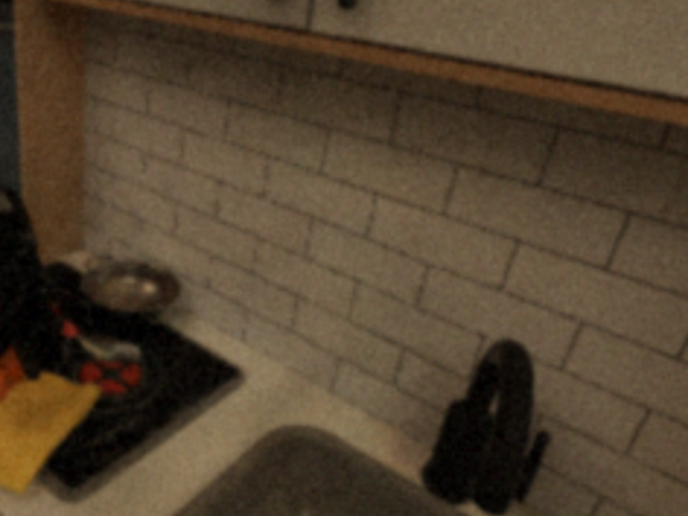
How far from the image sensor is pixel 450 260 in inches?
17.08

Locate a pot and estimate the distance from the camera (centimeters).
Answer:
[112,281], 56.5 centimeters

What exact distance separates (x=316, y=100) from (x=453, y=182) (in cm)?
11.8

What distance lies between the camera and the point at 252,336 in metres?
0.55

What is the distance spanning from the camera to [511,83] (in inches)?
12.57

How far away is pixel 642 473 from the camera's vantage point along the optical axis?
0.42 meters

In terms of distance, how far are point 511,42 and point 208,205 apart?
0.30 metres

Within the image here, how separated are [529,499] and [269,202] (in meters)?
0.29

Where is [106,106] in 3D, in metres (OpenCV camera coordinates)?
(-0.249, -0.158, 0.552)

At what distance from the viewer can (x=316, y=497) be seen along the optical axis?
473 mm

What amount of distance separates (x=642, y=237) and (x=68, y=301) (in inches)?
18.53

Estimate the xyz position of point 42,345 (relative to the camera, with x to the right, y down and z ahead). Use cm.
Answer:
(-20.6, 5.9, 35.8)

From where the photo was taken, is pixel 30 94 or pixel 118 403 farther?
pixel 30 94

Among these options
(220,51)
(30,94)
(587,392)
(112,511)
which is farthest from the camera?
(30,94)

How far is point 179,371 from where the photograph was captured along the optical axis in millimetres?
486

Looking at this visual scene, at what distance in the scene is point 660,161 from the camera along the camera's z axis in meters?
0.36

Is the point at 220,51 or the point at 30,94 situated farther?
the point at 30,94

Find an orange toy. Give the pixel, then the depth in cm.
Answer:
(1,377), 36.4 cm

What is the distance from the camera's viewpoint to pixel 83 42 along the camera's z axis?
53.7 cm
